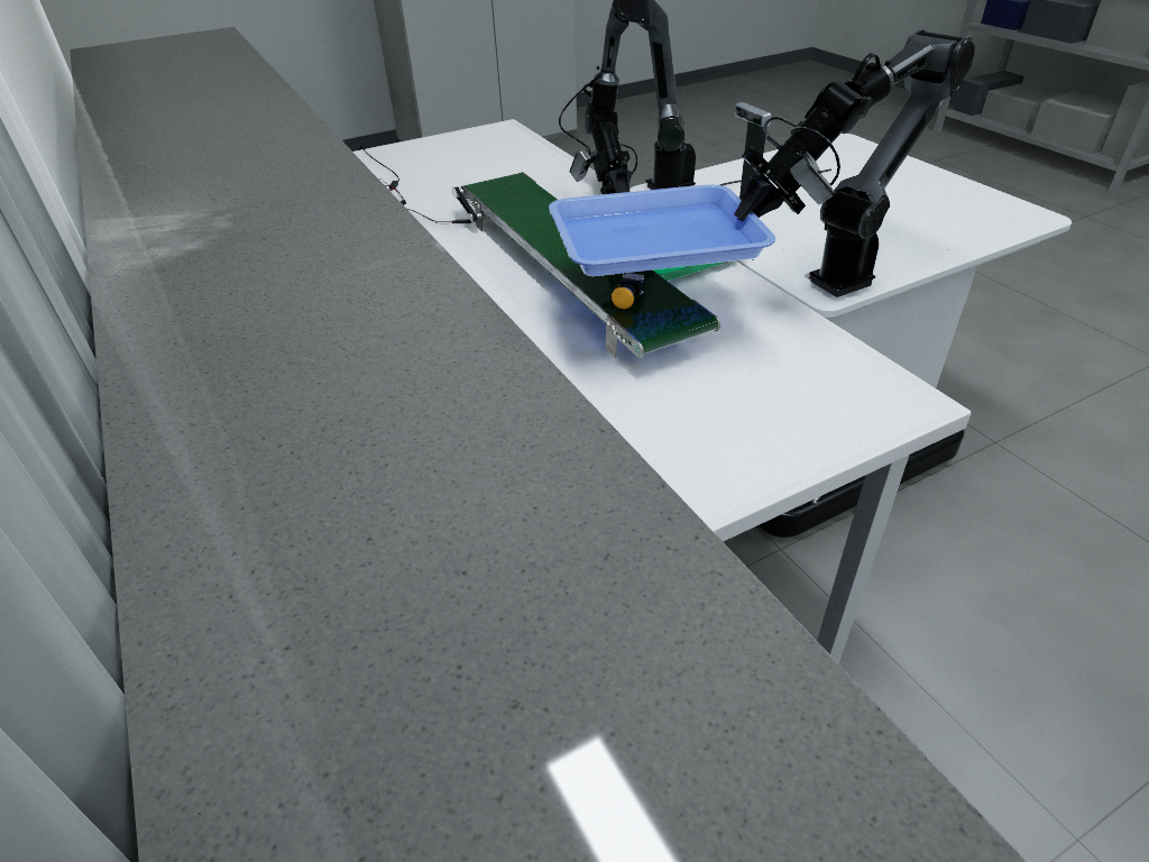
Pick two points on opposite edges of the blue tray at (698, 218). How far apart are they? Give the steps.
Real size ≈ 32.0 cm
Edge pixels: (561, 239), (759, 219)
Size in pixels = √((759 - 561)² + (239 - 219)²) = 199 px
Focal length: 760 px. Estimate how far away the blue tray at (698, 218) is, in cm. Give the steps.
Distance from the camera = focal length · real size / size in pixels = 760 · 32.0 / 199 = 122.2 cm
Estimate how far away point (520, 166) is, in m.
1.954
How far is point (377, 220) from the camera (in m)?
1.507
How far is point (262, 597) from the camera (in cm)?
79.2
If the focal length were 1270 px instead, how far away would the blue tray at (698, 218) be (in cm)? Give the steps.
Distance from the camera = focal length · real size / size in pixels = 1270 · 32.0 / 199 = 204.2 cm
